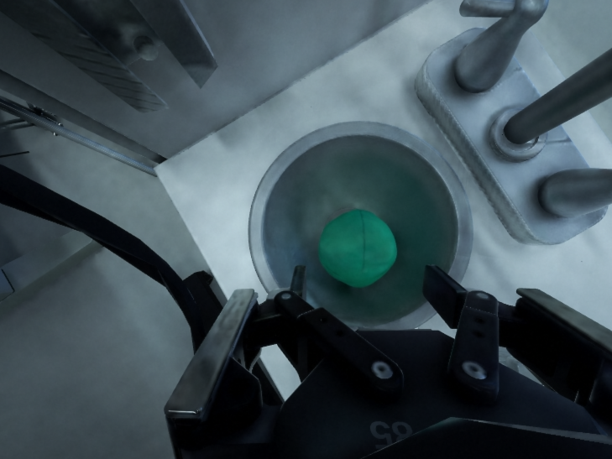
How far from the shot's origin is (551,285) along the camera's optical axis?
0.17m

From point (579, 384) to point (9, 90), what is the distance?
0.823ft

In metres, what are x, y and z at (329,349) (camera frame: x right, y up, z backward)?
(0.008, -0.039, -0.077)

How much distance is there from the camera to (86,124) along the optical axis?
135 mm

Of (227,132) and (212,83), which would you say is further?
(227,132)

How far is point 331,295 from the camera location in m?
0.21

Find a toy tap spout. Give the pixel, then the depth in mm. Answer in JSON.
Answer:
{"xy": [588, 80], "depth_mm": 105}

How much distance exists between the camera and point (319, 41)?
0.535ft

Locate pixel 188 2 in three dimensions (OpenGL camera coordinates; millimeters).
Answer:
(-50, 97, -104)

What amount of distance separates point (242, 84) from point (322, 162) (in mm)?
83

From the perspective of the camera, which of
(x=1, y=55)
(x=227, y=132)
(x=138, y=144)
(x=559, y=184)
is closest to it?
(x=1, y=55)

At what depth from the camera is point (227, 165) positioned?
0.19 m

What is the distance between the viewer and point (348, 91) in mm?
183

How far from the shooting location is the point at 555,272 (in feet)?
0.55

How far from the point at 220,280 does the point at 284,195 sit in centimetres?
8.5

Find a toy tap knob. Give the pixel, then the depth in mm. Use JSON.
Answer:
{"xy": [570, 201], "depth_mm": 135}

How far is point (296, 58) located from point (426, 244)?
17.5 centimetres

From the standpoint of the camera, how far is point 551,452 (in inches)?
1.20

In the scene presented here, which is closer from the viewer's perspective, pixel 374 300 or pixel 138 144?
pixel 138 144
